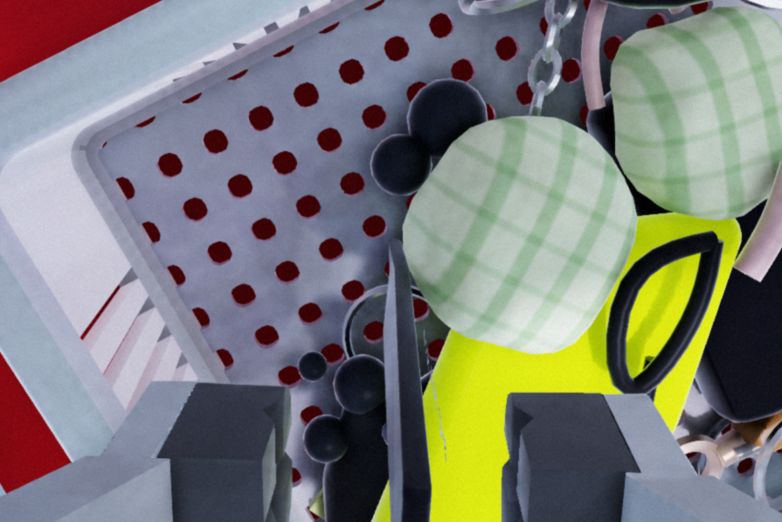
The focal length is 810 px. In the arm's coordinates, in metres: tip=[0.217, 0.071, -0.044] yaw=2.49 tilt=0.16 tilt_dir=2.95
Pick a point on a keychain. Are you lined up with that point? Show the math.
Keychain: at (717, 93)
Where the gripper would land: (391, 416)
Error right in the picture ~ 0.049 m
Error up in the picture ~ 0.038 m
Picture right, in the arm's axes = (cos(yaw), sin(yaw)) = (cos(2.49), sin(2.49)) = (-0.795, 0.606)
Picture up, in the arm's axes = (-sin(yaw), cos(yaw)) = (-0.606, -0.795)
Move = error right * picture right + error up * picture up = 0.049 * (-0.795, 0.606) + 0.038 * (-0.606, -0.795) = (-0.062, -0.001) m
New position = tip + move = (0.217, 0.071) + (-0.062, -0.001) = (0.155, 0.070) m
Length of the move = sqrt((-0.062)**2 + (-0.001)**2) = 0.062 m
Lined up (within 0.02 m)? 0.062 >= 0.02, so no
